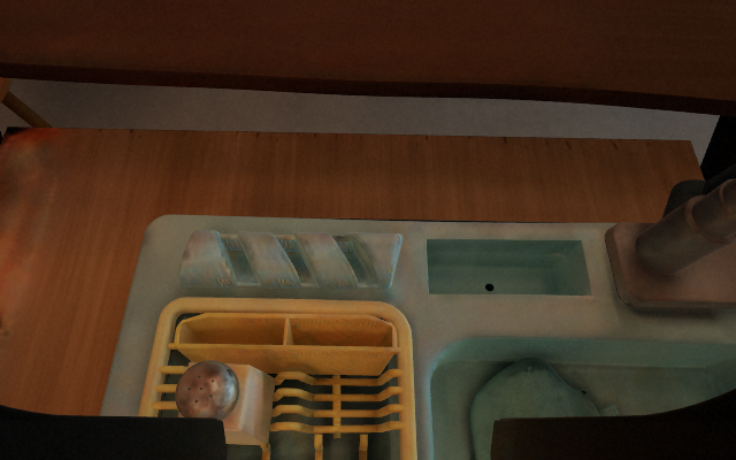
| the yellow dish rack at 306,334 depth along approach from the jaw tips (cm) | 13.5 |
| the spot at 6,32 lateral offset from jaws (cm; positive means right) | -23.8 |
| sideways offset of the faucet spout from fingertips (cm; positive means right) | 16.2 |
| the faucet spout forward offset from the gripper tips along the gripper's pointing direction (cm) | 11.9 |
| wrist-cam vertical offset from the gripper's centerline to the faucet spout (cm; use signs: + is up) | 1.2 |
| lateral move to align with the spot at 730,259 (cm; count right as positive) | 20.8 |
| the yellow dish rack left-right offset relative to the gripper (cm; count right as positive) | -3.2 |
